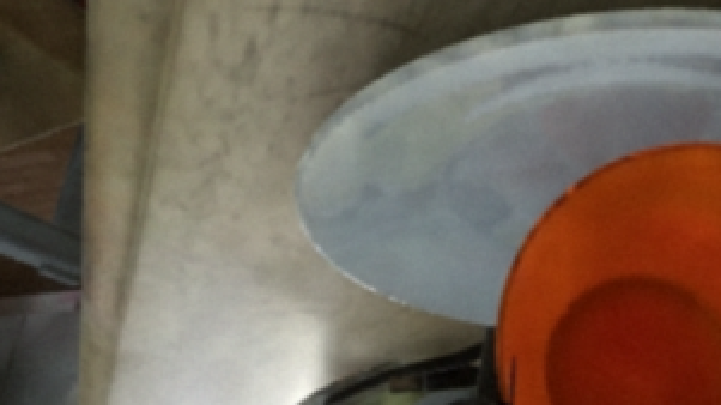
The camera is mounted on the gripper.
measured depth of the spot at pixel (x=295, y=140) - 19.9 cm
the spot at pixel (x=480, y=3) observed depth - 14.5 cm
which nearer the spot at pixel (x=168, y=159) or the spot at pixel (x=305, y=171) - the spot at pixel (x=305, y=171)
the spot at pixel (x=621, y=291) z distance from camera - 20.1 cm
closer to camera (the spot at pixel (x=643, y=401) vs the spot at pixel (x=53, y=109)) - the spot at pixel (x=643, y=401)
distance the spot at pixel (x=53, y=109) to the spot at pixel (x=621, y=291) - 25.3 cm
